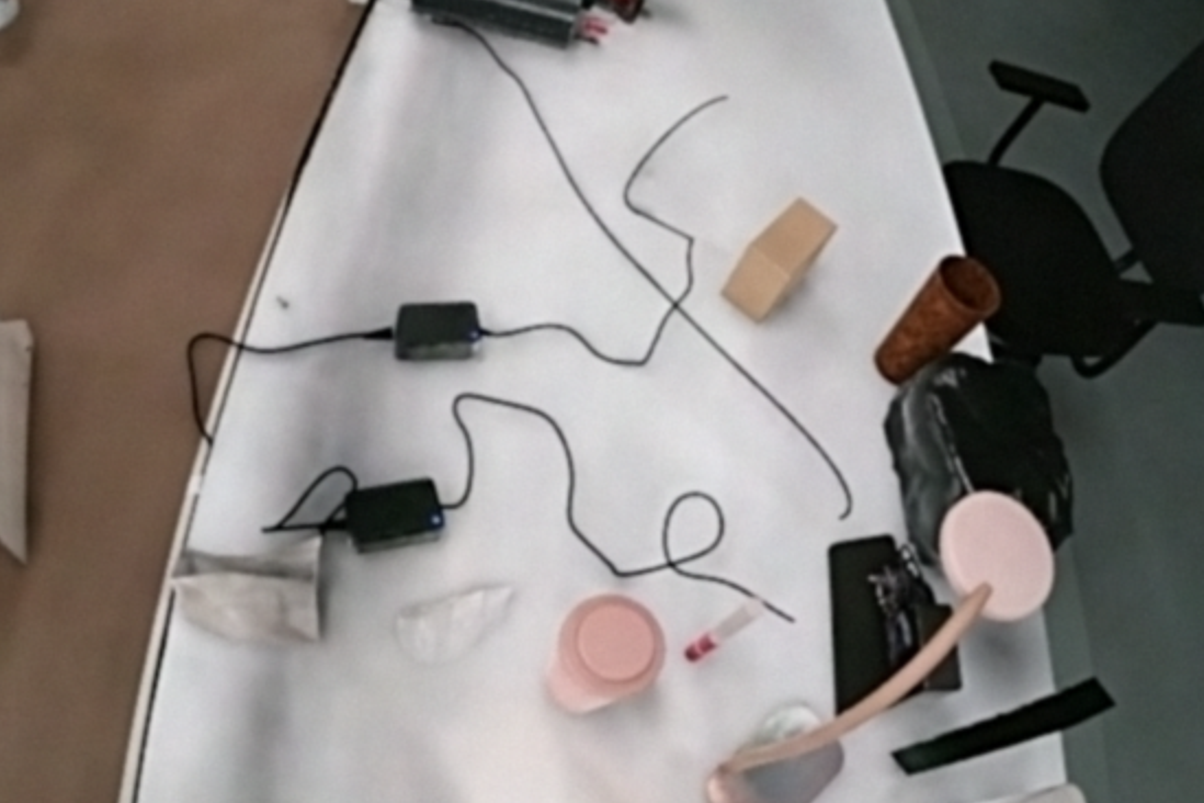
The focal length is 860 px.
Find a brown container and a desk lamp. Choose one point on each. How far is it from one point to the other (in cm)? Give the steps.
Brown container: at (966, 303), depth ≈ 95.7 cm
Desk lamp: at (994, 549), depth ≈ 51.0 cm
Difference in the image plane ≈ 23.0 cm
Depth difference = 95.7 − 51.0 = 44.7 cm
Total distance = √(difference in the image plane² + depth difference²) = √(23.0² + 44.7²) = 50.3 cm
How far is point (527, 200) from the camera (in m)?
1.011
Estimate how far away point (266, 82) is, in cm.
99.2
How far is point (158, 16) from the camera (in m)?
1.007
